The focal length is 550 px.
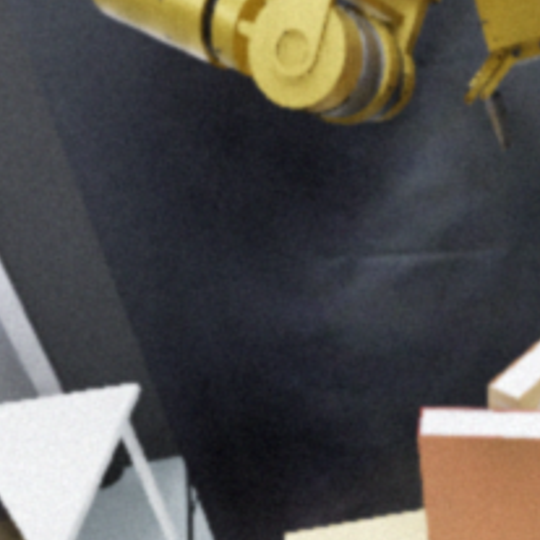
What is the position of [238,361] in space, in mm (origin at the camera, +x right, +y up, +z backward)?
(-43, -174, -1073)

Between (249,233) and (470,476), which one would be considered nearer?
(470,476)

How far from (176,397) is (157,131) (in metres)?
0.516

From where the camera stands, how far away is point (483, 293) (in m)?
0.945

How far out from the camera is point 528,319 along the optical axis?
0.943 m

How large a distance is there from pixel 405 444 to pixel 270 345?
1.232 feet

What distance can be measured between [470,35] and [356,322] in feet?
1.711

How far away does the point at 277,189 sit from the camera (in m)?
0.912

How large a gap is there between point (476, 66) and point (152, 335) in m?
0.719

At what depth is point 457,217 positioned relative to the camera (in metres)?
0.890

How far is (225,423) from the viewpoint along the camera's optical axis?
115.3 cm

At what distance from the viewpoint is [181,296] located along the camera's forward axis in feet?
3.368

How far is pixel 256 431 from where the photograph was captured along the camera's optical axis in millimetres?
1151

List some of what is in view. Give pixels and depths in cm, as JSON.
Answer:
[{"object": "red book", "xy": [494, 486], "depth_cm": 51.1}]

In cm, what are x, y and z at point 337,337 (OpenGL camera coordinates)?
(13.9, -13.0, -103.2)

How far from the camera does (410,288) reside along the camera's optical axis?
96.7 centimetres

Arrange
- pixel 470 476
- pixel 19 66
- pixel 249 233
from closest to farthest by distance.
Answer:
pixel 470 476 < pixel 249 233 < pixel 19 66
